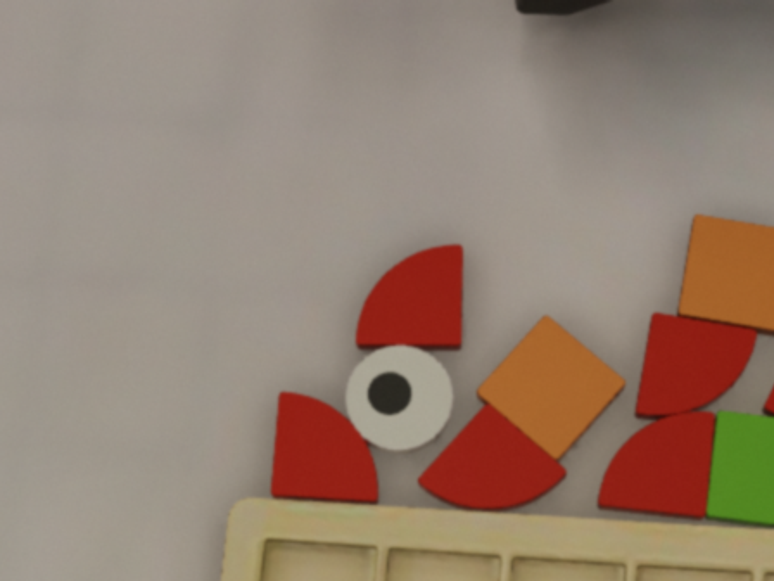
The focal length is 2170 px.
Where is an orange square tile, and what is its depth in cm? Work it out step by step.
Location: (719, 251)
Edges: (730, 324), (747, 223)
Size in pixels = √((747 − 730)² + (324 − 223)²) = 102 px
Physical size ≈ 2.5 cm
Distance = focal length × physical size ÷ size in pixels = 2170 × 2.5 ÷ 102 = 53.2 cm
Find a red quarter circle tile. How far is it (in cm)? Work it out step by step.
Location: (669, 384)
Edges: (643, 364), (737, 381)
Size in pixels = √((737 − 643)² + (381 − 364)²) = 96 px
Physical size ≈ 2.2 cm
Distance = focal length × physical size ÷ size in pixels = 2170 × 2.2 ÷ 96 = 49.7 cm
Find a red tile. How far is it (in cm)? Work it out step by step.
Location: (432, 293)
Edges: (366, 297), (462, 297)
Size in pixels = 462 − 366 = 96 px
Physical size ≈ 2.2 cm
Distance = focal length × physical size ÷ size in pixels = 2170 × 2.2 ÷ 96 = 49.7 cm
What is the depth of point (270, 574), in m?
0.49
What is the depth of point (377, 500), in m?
0.50
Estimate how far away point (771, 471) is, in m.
0.49
